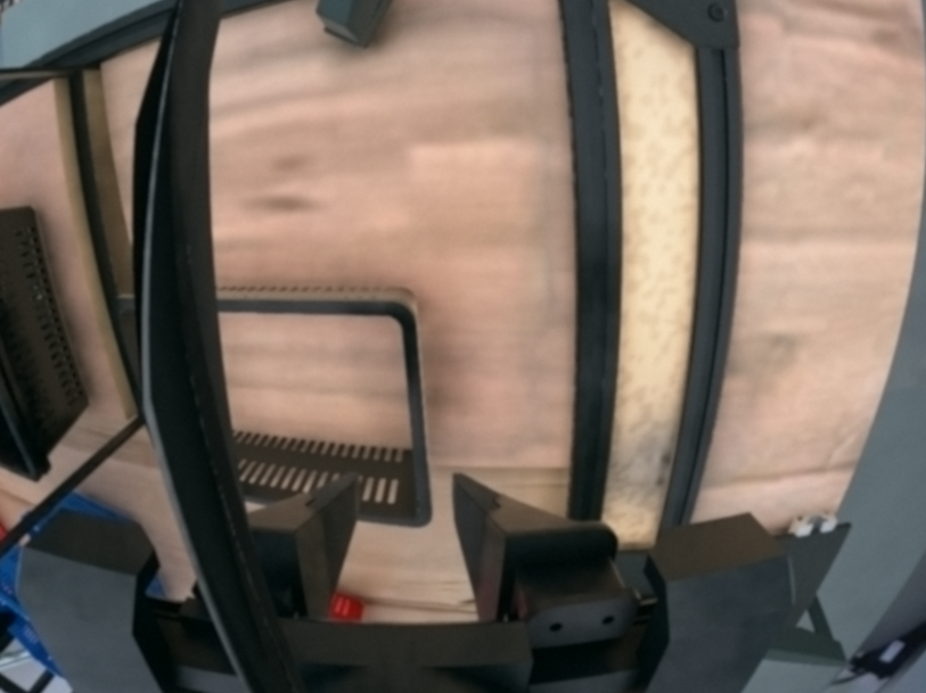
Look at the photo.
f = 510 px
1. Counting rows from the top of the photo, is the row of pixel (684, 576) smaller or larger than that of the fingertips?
larger
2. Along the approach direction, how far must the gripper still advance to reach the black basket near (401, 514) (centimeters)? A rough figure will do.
4
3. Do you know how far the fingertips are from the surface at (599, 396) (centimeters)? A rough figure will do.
11
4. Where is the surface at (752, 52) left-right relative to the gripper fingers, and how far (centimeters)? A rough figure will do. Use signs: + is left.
-14
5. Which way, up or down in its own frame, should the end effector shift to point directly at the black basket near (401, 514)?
down
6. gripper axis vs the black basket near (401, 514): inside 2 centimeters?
nope
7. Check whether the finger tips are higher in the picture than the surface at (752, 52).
nope
